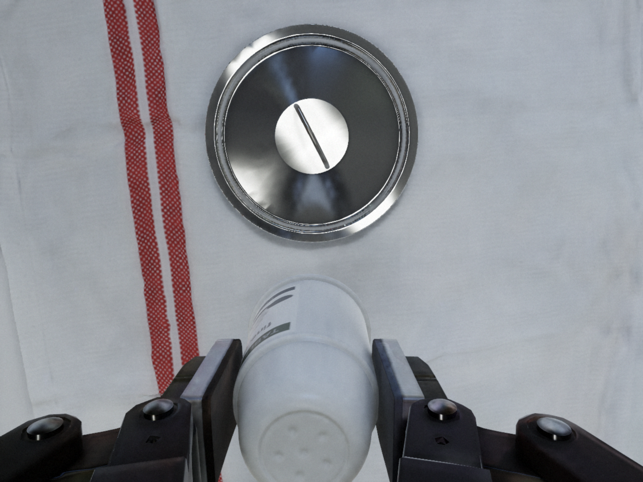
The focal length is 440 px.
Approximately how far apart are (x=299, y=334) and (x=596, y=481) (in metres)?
0.066

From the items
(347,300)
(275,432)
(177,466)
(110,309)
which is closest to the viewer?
(177,466)

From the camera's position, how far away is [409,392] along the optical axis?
0.307 ft

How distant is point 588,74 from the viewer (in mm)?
208

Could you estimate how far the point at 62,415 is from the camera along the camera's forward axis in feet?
0.270

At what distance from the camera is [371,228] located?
0.219 metres

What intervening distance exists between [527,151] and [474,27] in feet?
0.207

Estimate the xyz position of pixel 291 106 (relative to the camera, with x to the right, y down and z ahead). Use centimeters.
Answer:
(-1.4, -6.2, 20.4)

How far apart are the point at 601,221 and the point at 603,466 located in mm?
181

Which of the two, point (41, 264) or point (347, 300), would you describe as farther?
point (41, 264)

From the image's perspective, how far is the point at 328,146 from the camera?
207 millimetres

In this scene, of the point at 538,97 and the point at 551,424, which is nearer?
the point at 551,424

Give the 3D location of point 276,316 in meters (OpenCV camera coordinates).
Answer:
(-0.013, 0.022, 0.130)

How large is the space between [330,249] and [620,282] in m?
0.146

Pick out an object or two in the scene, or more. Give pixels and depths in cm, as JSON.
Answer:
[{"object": "white small bottle", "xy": [308, 321], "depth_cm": 11.9}]

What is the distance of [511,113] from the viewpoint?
21.2cm

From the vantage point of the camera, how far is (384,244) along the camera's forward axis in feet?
0.722

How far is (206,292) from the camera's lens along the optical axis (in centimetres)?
22.2
